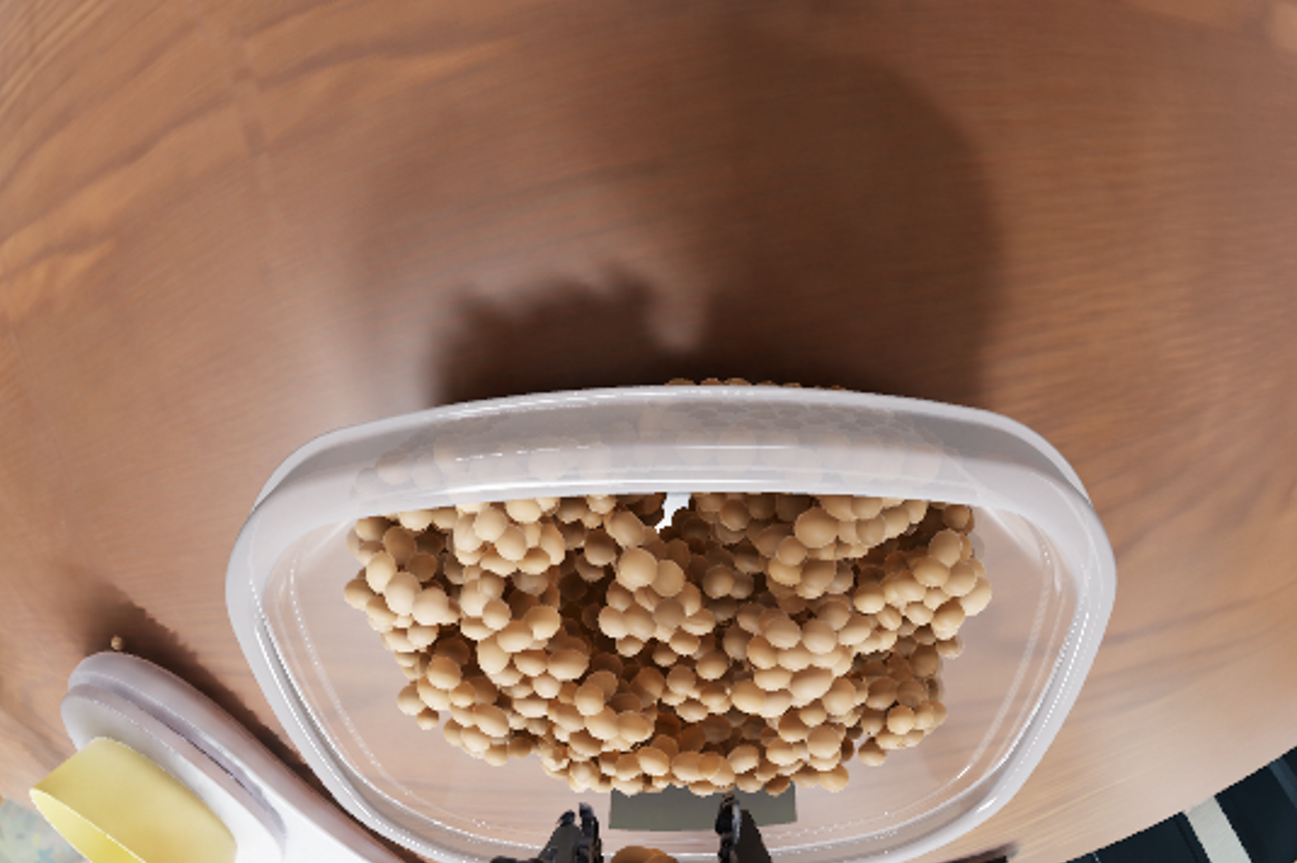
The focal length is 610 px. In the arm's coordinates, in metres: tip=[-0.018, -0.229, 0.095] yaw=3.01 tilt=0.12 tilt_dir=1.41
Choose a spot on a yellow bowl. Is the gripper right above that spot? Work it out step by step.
Yellow bowl: at (95, 818)
Going straight down, the gripper lands at: (663, 665)
Offset right in the image ≈ -0.234 m
Offset up in the image ≈ -0.091 m
Image right, in the arm's axes = (cos(yaw), sin(yaw)) = (cos(3.01), sin(3.01)) = (-0.991, 0.131)
Image up, in the arm's axes = (-sin(yaw), cos(yaw)) = (-0.131, -0.991)
Move = offset right · image right + offset up · image up = -0.234 · (-0.991, 0.131) + (-0.091) · (-0.131, -0.991) = (0.244, 0.060) m
Goal = tip + move = (-0.018, -0.229) + (0.244, 0.060) = (0.226, -0.169) m
Length of the move = √(0.244² + 0.060²) = 0.251 m
Lined up (within 0.02 m)? 0.251 ≥ 0.02, so no
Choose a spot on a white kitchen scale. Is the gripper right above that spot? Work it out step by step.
White kitchen scale: at (187, 728)
Going straight down, the gripper lands at: (663, 665)
Offset right in the image ≈ -0.208 m
Offset up in the image ≈ -0.087 m
Image right, in the arm's axes = (cos(yaw), sin(yaw)) = (cos(3.01), sin(3.01)) = (-0.991, 0.131)
Image up, in the arm's axes = (-sin(yaw), cos(yaw)) = (-0.131, -0.991)
Move = offset right · image right + offset up · image up = -0.208 · (-0.991, 0.131) + (-0.087) · (-0.131, -0.991) = (0.218, 0.059) m
Goal = tip + move = (-0.018, -0.229) + (0.218, 0.059) = (0.200, -0.170) m
Length of the move = √(0.218² + 0.059²) = 0.226 m
Lined up (within 0.02 m)? 0.226 ≥ 0.02, so no
